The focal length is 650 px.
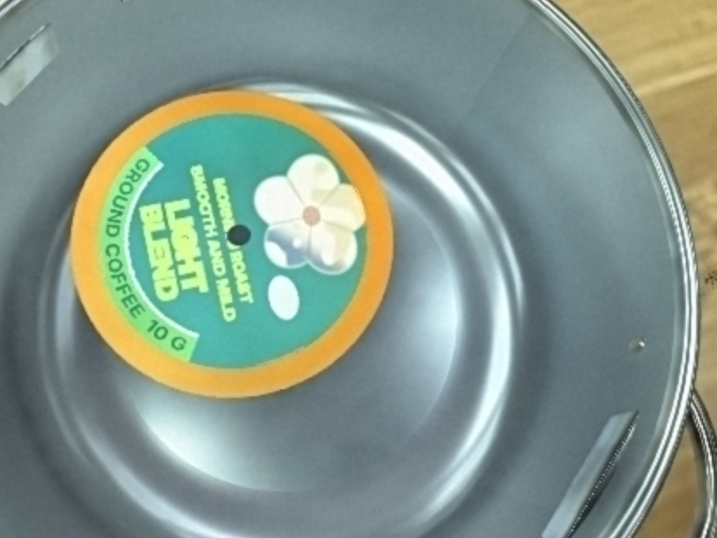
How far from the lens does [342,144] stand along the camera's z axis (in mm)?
109

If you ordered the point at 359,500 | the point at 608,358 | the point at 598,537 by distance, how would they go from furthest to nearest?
the point at 359,500 → the point at 608,358 → the point at 598,537

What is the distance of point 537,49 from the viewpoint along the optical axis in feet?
0.380

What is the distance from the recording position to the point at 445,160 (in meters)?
0.156

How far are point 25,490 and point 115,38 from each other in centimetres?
8.2

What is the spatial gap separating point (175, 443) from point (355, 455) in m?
0.038

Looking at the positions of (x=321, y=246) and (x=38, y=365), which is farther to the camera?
(x=38, y=365)

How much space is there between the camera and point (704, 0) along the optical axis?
18.4 centimetres

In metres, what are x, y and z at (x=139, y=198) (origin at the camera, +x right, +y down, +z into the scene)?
(-0.035, -0.011, 0.102)

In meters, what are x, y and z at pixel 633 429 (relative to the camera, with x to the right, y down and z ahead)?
(0.041, 0.024, 0.101)

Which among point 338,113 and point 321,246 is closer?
point 321,246

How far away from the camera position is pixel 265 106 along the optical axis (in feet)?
0.356

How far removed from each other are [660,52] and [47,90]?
154mm

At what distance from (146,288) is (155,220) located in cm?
1.1

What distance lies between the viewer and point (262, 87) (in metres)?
0.153

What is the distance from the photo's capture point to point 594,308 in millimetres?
125

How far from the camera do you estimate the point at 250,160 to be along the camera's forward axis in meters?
0.106
